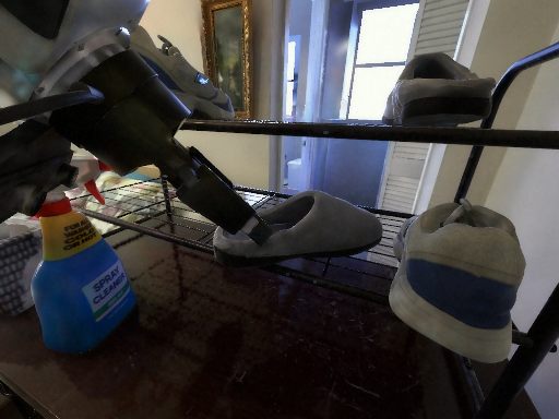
Q1. How far is the grey slide at (426, 90) to the blue spray bottle at (66, 279)?
[1] 18.5 inches [2] 9.3 inches [3] 4.7 inches [4] 2.3 inches
A1. 1

Q2. Compared with the black metal shoe rack at (534, 139), is the blue spray bottle at (66, 279) farther from the camera?
[1] No [2] Yes
A2. 2

Q3. Please estimate how far the spot at pixel (232, 314) lies from the spot at pixel (284, 387).
[1] 5.8 inches [2] 10.9 inches
A3. 1

Q4. How far from the camera would you say the grey slide at (426, 90) is?
[1] 17.4 inches [2] 37.6 inches [3] 3.8 inches [4] 8.1 inches
A4. 4

Q5. is the spot at pixel (11, 132) more distant from the lens than the grey blue sneaker at (453, 298)
[1] Yes [2] No
A5. 2

Q6. How far off is the grey blue sneaker at (453, 298) from the black metal shoe rack at (534, 139)?
[1] 3.0 inches [2] 14.0 inches [3] 5.0 inches [4] 8.4 inches
A6. 3

Q7. Can you estimate how far the spot at pixel (11, 132) is from the spot at pixel (55, 253)?
[1] 20.8 inches [2] 9.6 inches
A7. 2

